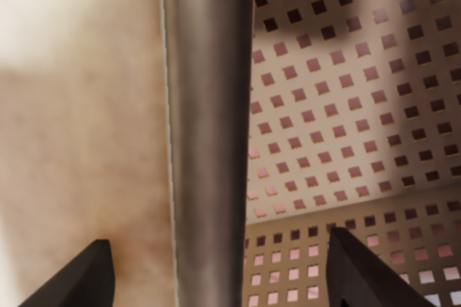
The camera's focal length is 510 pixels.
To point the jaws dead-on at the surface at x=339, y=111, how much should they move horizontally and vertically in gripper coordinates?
59 mm right and 43 mm down
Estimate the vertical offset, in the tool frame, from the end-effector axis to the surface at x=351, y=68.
19 mm down
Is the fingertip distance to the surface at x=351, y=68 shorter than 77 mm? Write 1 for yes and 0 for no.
0
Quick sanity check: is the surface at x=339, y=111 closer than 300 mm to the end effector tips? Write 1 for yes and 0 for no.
1
